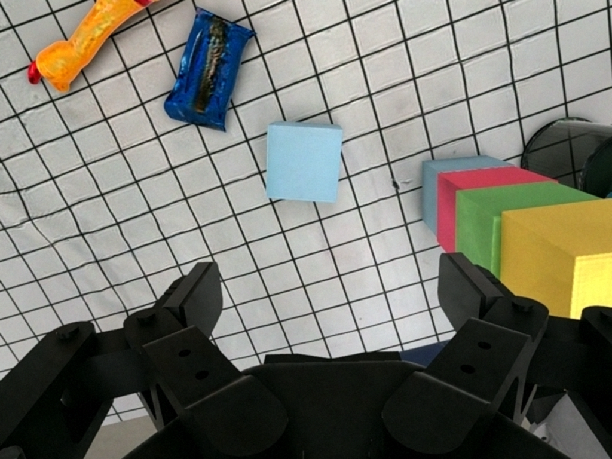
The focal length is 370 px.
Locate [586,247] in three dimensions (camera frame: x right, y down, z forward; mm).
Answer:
(123, 8, 163)

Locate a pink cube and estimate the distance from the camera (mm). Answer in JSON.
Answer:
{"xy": [446, 239], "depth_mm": 343}

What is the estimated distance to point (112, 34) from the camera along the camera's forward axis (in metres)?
0.392

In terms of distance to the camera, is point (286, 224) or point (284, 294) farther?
point (284, 294)

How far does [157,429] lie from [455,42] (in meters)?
0.417

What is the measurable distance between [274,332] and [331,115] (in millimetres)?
287

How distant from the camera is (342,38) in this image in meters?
0.382

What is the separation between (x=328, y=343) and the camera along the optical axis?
0.498m

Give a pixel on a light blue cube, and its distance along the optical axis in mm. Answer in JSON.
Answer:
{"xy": [312, 151], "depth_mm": 351}

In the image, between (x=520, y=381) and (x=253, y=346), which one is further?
(x=253, y=346)

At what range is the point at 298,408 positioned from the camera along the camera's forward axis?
0.070 meters

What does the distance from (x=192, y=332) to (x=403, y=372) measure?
0.047 meters

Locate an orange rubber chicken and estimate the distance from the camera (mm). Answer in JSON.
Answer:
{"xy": [57, 60], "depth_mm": 373}

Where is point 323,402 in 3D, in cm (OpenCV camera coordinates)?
(0.3, 3.3, 7.1)

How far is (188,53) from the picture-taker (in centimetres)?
37.5

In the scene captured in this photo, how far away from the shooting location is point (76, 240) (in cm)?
46.8

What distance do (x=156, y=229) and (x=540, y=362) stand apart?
442 mm

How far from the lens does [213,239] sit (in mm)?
462

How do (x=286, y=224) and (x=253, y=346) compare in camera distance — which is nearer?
(x=286, y=224)

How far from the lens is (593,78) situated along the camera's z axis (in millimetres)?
383
